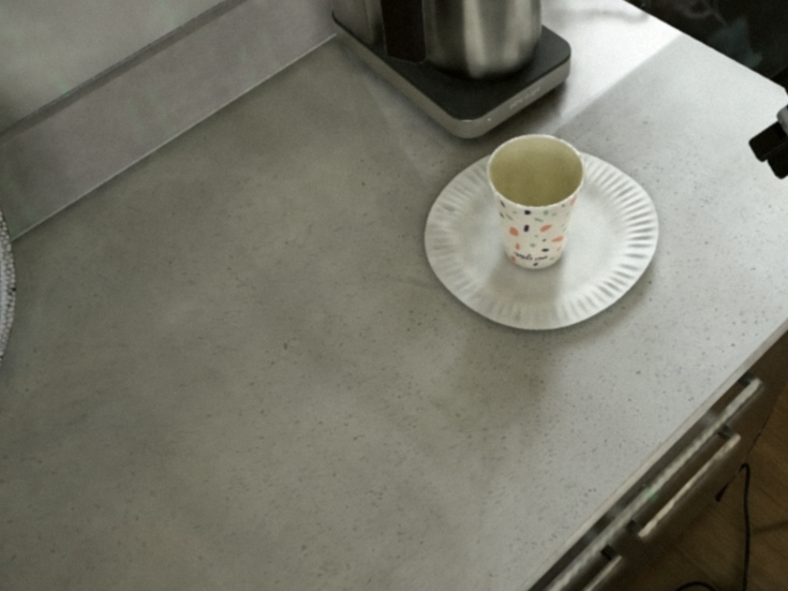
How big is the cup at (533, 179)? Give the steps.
Physical size ≈ 12.4 cm
Opposite edges: (509, 257), (548, 135)
Size in pixels = √((548 − 509)² + (257 − 135)²) = 128 px
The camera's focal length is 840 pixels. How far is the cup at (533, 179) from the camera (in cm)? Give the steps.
Depth = focal length × physical size / size in pixels = 840 × 12.4 / 128 = 81.4 cm
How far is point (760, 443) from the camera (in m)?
1.669
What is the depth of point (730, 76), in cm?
94.9
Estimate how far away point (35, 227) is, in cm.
90.8
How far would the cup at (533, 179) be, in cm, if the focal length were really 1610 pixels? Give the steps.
Depth = focal length × physical size / size in pixels = 1610 × 12.4 / 128 = 156.0 cm
